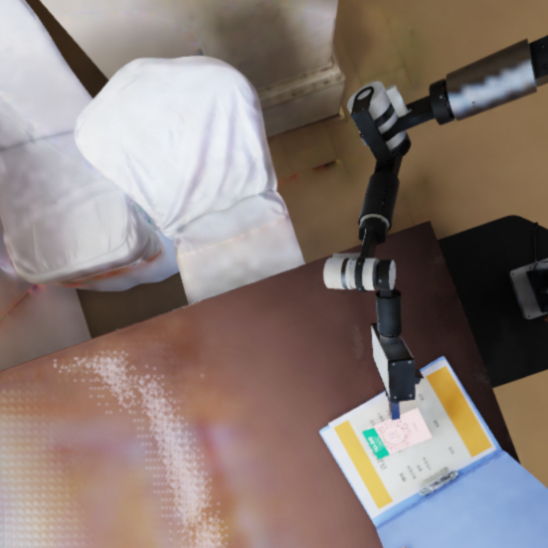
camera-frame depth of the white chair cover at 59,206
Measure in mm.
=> Close to 1204 mm.
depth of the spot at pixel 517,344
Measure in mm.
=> Close to 1235 mm.
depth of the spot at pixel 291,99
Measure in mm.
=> Close to 1422 mm.
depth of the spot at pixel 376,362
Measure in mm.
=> Close to 752 mm.
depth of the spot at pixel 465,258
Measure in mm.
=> Close to 1269 mm.
